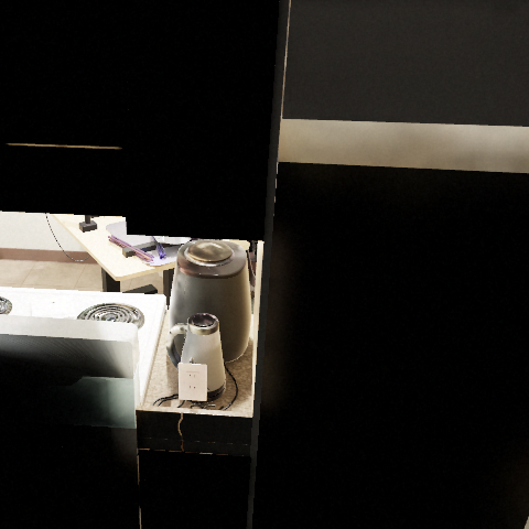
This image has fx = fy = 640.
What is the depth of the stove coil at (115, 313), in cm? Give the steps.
Real span: about 15.0 cm
Edges: (91, 311), (134, 315)
Span in the image = sqrt((134 - 91)^2 + (315 - 311)^2) = 43 px
Depth = focal length * real span / span in the image = 640 * 15.0 / 43 = 223.3 cm
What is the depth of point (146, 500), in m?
1.839
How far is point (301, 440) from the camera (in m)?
1.718
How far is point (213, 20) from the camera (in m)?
1.218
